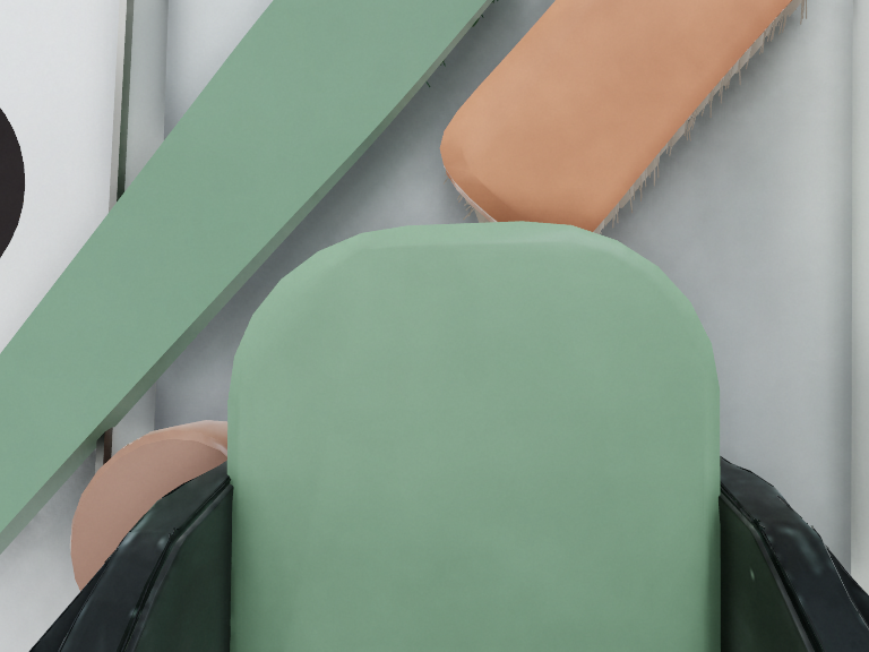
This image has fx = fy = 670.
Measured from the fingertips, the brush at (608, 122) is 0.065 m away.
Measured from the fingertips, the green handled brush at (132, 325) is 0.072 m away.
